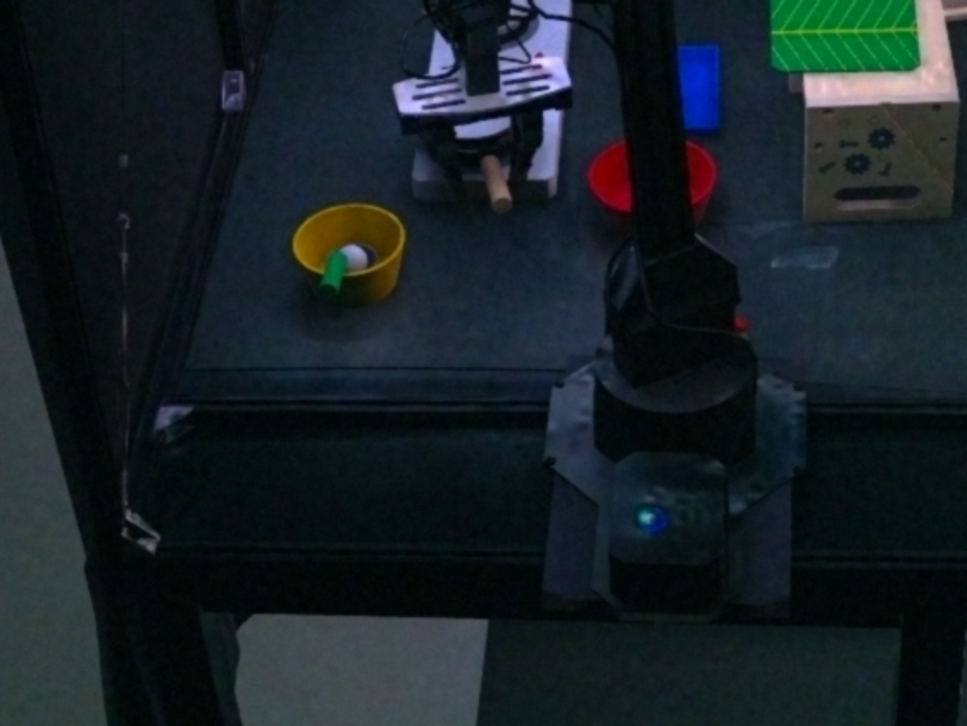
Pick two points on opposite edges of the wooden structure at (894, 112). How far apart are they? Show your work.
Real size ≈ 12.8 cm
Edges: (805, 122), (958, 105)
Size in pixels = √((958 − 805)² + (122 − 105)²) = 154 px
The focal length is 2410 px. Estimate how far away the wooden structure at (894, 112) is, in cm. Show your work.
Distance = focal length × real size ÷ size in pixels = 2410 × 12.8 ÷ 154 = 200.3 cm
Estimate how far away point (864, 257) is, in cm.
208.4
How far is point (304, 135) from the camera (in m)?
2.289
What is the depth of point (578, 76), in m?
2.318
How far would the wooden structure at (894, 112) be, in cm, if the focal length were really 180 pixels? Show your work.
Distance = focal length × real size ÷ size in pixels = 180 × 12.8 ÷ 154 = 15.0 cm
